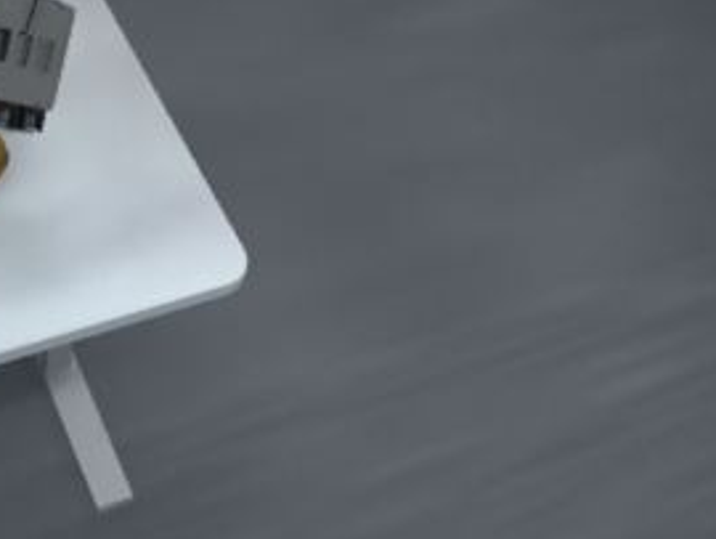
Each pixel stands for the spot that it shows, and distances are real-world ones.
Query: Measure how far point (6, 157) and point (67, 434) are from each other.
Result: about 0.71 m
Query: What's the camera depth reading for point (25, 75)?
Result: about 1.15 m
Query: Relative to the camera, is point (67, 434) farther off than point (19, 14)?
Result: yes
